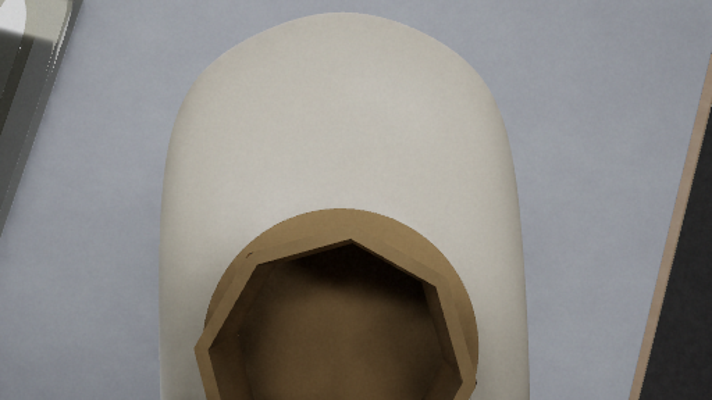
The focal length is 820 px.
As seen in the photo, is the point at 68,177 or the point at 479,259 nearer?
the point at 479,259

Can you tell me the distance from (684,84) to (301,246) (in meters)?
0.242

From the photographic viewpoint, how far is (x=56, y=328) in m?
0.285

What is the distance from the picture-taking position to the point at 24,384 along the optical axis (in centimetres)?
28.3

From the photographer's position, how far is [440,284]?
0.086m

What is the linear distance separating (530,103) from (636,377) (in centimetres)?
10.9

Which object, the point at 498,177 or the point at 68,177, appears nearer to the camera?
the point at 498,177

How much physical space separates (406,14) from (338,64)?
18.6cm

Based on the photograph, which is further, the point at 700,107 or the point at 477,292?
the point at 700,107

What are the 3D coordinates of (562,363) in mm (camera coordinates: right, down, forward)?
(71, 56, 283)

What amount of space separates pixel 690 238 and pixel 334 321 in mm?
849

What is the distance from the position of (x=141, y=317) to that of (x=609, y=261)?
0.538 ft

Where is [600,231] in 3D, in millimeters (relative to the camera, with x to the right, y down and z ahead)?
(85, 11, 286)

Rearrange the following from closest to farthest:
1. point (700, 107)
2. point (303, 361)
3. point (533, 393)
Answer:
1. point (303, 361)
2. point (533, 393)
3. point (700, 107)

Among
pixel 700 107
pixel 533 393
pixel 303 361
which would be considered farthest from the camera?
pixel 700 107

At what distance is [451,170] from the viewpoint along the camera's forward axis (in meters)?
0.110

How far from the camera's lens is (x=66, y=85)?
29.1 centimetres

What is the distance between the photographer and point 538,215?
28.7 centimetres

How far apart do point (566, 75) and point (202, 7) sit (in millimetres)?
132

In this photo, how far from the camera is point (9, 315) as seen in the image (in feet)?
0.936

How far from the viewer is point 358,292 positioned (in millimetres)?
106

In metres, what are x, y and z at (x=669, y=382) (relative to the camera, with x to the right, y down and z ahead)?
(0.330, 0.192, 0.863)

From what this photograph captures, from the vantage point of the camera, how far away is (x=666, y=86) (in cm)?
29.0
